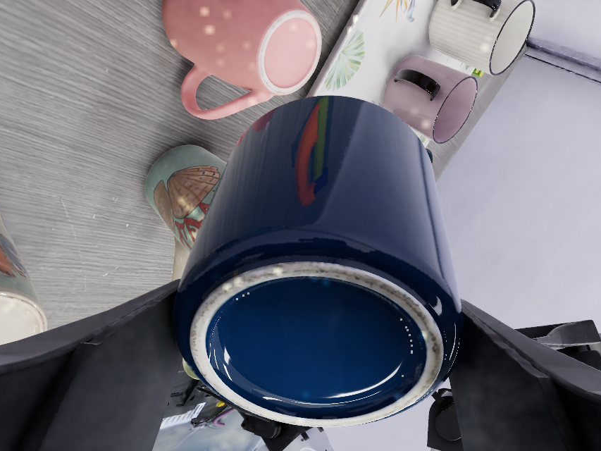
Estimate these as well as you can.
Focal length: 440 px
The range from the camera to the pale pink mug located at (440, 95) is 51.3 cm.
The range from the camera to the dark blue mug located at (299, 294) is 11.4 cm.
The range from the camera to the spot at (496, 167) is 86.9 cm.
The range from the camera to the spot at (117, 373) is 9.9 cm.
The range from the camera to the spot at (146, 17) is 33.1 cm.
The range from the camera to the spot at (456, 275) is 87.5 cm.
